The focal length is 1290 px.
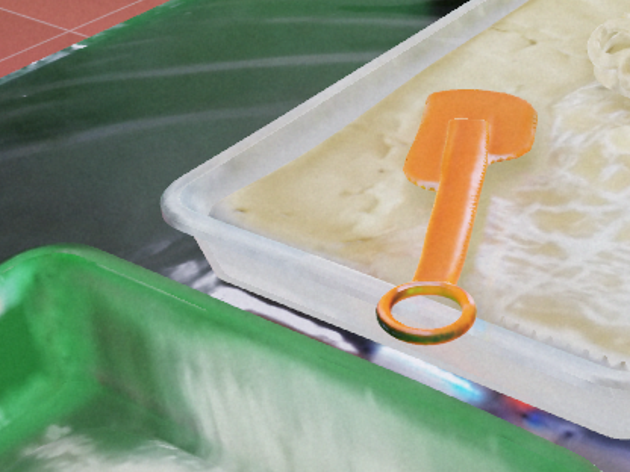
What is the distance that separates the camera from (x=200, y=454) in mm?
380

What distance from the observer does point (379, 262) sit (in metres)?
0.418

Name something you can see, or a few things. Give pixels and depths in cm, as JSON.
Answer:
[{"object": "clear plastic box", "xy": [615, 397], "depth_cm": 34.6}, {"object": "orange spatula", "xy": [450, 115], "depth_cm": 49.6}]

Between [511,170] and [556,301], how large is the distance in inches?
3.49

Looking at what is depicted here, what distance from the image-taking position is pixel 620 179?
455 mm

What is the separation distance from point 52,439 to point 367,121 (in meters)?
0.188

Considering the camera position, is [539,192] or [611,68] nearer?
[539,192]

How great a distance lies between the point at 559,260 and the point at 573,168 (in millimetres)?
60

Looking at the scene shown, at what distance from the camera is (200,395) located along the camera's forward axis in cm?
37.9

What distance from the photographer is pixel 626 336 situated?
37.5 cm

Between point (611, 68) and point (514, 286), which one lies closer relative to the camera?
point (514, 286)

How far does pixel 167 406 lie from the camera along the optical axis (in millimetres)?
389

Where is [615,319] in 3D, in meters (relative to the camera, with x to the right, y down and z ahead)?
(0.091, 0.025, 0.384)

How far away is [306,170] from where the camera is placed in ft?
1.582

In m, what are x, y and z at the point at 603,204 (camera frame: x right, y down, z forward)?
(0.100, -0.011, 0.444)

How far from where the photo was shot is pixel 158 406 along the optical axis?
0.391 meters

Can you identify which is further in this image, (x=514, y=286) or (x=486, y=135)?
(x=486, y=135)

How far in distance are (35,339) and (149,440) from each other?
0.167 ft
